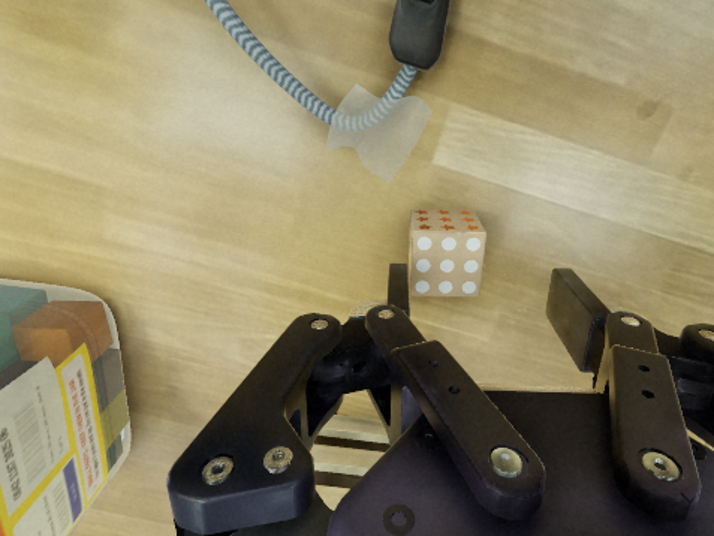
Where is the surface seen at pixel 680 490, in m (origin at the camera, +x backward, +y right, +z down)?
(-0.061, 0.050, 0.034)

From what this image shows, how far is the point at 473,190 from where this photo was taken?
7.22 inches

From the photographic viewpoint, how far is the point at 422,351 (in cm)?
9.5

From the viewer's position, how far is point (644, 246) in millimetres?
187

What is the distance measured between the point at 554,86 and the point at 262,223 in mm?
143

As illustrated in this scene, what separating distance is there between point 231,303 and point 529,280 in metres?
0.152

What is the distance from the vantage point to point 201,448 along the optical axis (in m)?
0.079

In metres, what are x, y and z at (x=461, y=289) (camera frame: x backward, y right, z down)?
(-0.172, 0.045, 0.009)

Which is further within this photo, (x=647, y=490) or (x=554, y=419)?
(x=554, y=419)

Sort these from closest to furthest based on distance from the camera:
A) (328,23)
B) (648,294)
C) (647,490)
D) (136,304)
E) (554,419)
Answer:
(647,490) → (554,419) → (328,23) → (648,294) → (136,304)

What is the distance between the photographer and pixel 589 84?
15.9 centimetres

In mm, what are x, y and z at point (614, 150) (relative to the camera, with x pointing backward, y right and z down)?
(-169, 114, -52)

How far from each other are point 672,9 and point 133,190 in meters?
0.240

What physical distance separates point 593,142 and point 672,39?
0.047 metres

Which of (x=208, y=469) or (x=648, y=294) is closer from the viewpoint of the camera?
(x=208, y=469)

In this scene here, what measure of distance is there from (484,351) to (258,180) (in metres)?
0.145

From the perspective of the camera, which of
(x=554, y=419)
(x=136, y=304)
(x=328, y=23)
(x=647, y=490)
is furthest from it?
(x=136, y=304)

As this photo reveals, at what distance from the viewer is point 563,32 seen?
0.152 metres

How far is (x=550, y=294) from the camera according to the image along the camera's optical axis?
157 millimetres

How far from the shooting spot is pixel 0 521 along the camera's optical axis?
0.172m

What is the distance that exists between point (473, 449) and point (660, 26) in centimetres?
17.9

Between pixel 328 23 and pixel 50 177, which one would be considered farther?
pixel 50 177

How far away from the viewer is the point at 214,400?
0.823 feet
